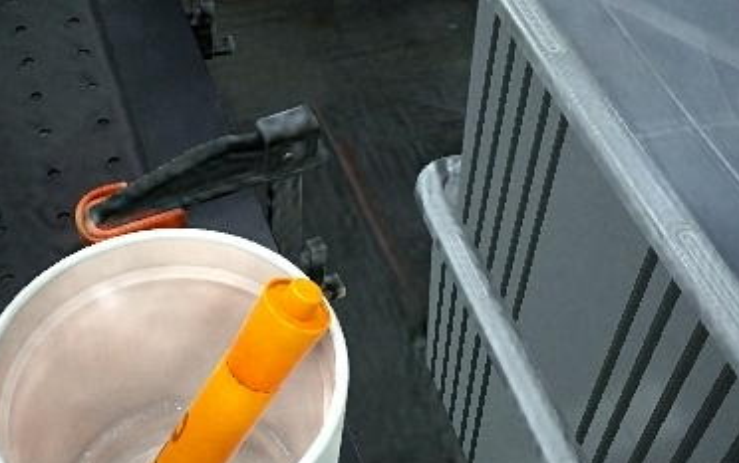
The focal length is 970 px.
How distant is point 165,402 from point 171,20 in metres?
0.254

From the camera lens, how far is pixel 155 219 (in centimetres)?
39.0

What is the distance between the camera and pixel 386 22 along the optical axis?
174.3 centimetres

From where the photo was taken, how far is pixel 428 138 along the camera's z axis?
1.553 m

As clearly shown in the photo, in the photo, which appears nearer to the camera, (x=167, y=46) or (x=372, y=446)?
(x=167, y=46)

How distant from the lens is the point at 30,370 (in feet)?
0.838

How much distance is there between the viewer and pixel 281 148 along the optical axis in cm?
39.5

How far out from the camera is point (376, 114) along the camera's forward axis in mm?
1580

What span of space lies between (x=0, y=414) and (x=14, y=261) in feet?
0.520

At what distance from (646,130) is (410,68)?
3.330 feet

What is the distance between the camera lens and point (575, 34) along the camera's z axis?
745 mm

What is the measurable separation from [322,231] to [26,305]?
3.806 ft

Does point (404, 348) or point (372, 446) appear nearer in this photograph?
point (372, 446)

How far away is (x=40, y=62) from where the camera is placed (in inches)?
18.21

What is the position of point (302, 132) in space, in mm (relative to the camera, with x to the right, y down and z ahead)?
(-27, -41, 395)

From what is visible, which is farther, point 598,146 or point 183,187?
point 598,146

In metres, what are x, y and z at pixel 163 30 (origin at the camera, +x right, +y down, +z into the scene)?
(-0.106, -0.104, 0.500)
